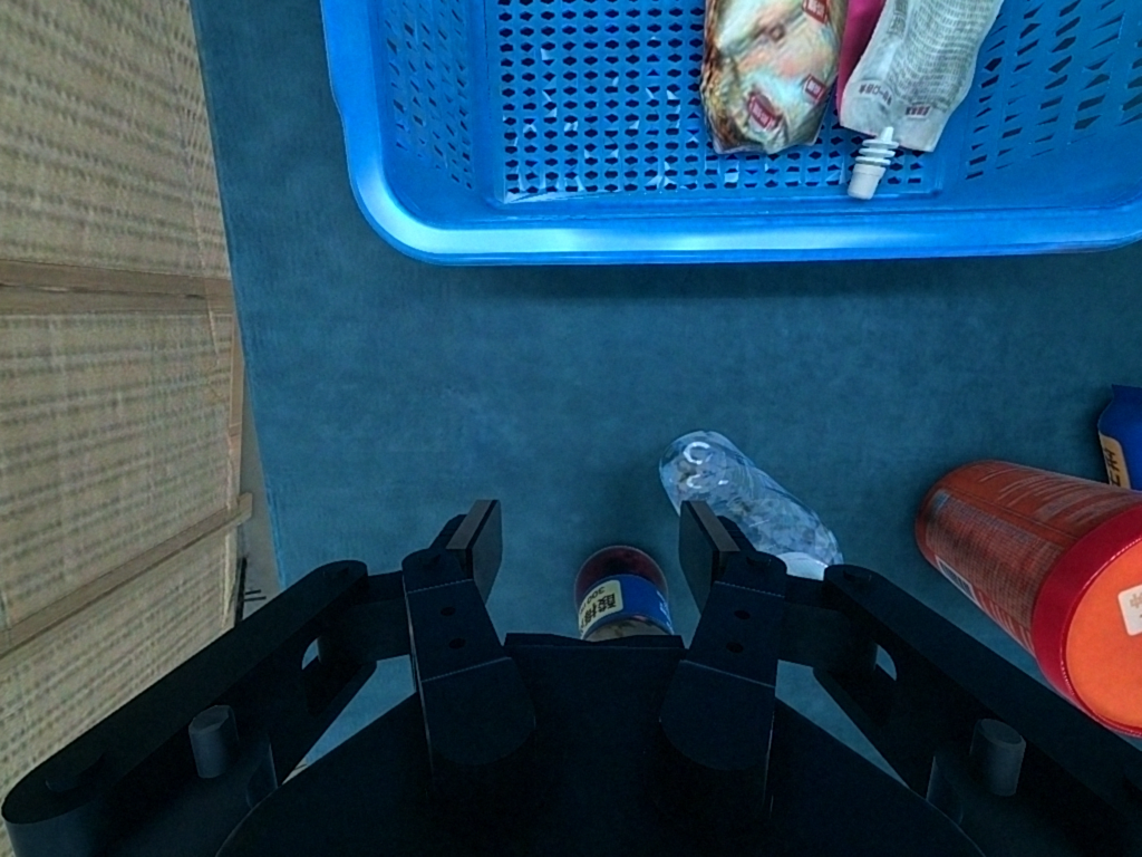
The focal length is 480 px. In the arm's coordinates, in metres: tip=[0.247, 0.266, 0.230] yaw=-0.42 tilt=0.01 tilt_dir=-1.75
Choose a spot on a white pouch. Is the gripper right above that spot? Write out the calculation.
White pouch: pixel (894, 94)
Going straight down, the gripper lands at: (587, 416)
Gap right in the picture ≈ 0.160 m
Gap up in the picture ≈ 0.179 m
Picture right, in the arm's axes = (cos(yaw), sin(yaw)) = (cos(-0.42), sin(-0.42)) = (0.913, -0.408)
Picture up, in the arm's axes = (-sin(yaw), cos(yaw)) = (0.408, 0.913)
Move = gap right × picture right + gap up × picture up = 0.160 × (0.913, -0.408) + 0.179 × (0.408, 0.913) = (0.219, 0.098) m
Target = tip + move = (0.247, 0.266) + (0.219, 0.098) = (0.466, 0.364) m
Distance to move = √(0.219² + 0.098²) = 0.240 m
Lined up (within 0.02 m)? 0.240 ≥ 0.02, so no
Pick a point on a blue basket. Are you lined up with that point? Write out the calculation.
Blue basket: pixel (452, 229)
Going straight down, the gripper lands at: (587, 416)
Gap right in the picture ≈ -0.058 m
Gap up in the picture ≈ 0.102 m
Picture right, in the arm's axes = (cos(yaw), sin(yaw)) = (cos(-0.42), sin(-0.42)) = (0.913, -0.408)
Picture up, in the arm's axes = (-sin(yaw), cos(yaw)) = (0.408, 0.913)
Move = gap right × picture right + gap up × picture up = -0.058 × (0.913, -0.408) + 0.102 × (0.408, 0.913) = (-0.011, 0.117) m
Target = tip + move = (0.247, 0.266) + (-0.011, 0.117) = (0.236, 0.383) m
Distance to move = √((-0.011)² + 0.117²) = 0.118 m
Lined up (within 0.02 m)? 0.118 ≥ 0.02, so no
